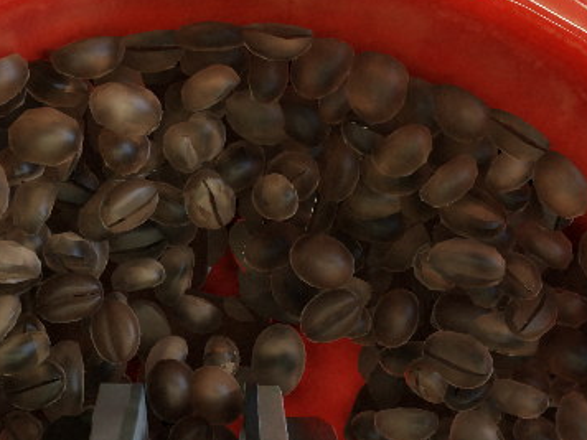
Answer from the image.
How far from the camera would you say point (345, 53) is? About 18.9 centimetres
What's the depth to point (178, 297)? About 20.9 centimetres
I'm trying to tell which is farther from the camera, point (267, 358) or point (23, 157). Point (267, 358)
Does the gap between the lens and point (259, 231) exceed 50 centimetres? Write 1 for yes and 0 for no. 0
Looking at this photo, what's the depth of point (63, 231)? About 20.0 centimetres
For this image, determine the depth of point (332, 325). About 19.9 centimetres
